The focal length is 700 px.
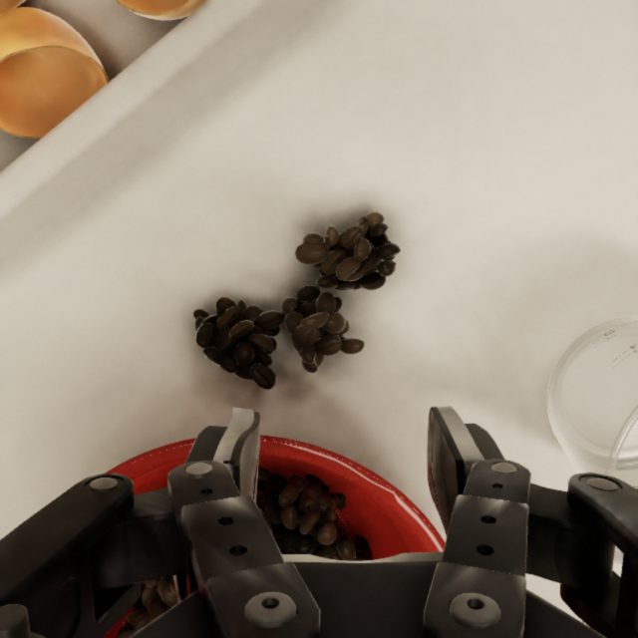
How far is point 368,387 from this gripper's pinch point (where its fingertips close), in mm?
100

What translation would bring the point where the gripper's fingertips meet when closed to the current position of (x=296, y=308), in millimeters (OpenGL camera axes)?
(-16, 36, -86)

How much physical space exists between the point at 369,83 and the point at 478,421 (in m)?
0.142

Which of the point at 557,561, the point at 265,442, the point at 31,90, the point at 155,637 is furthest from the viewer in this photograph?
the point at 31,90

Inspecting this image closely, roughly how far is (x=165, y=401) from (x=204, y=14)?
149 millimetres

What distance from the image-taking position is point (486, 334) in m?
0.285

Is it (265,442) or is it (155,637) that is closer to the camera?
(155,637)

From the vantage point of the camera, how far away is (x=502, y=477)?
0.455ft

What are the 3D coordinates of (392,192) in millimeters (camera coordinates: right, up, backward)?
(28, 49, -273)

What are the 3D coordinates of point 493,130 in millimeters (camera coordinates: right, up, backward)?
(67, 72, -268)

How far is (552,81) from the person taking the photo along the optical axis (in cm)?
26.4

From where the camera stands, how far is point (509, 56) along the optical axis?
0.860 feet

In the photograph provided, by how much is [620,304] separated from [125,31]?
0.723ft

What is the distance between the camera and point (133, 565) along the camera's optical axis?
5.36 inches

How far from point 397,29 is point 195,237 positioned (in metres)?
0.109

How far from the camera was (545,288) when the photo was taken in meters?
0.281

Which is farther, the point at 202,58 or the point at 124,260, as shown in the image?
the point at 124,260

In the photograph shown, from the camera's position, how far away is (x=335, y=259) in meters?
0.263

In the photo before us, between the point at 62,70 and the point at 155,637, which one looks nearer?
the point at 155,637

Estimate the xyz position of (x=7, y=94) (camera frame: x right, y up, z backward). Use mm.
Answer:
(-115, 83, -258)

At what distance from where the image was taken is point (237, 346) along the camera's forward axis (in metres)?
0.264

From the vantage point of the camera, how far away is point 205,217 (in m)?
0.275

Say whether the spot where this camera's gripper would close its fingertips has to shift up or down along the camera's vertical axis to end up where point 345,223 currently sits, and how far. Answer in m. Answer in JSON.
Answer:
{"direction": "up", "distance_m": 0.069}

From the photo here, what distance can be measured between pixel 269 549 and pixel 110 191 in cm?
20.0

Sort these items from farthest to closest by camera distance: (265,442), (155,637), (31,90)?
1. (31,90)
2. (265,442)
3. (155,637)

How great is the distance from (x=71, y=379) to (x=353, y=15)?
7.12 inches

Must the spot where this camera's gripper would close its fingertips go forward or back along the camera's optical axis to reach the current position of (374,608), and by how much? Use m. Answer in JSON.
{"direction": "back", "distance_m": 0.089}
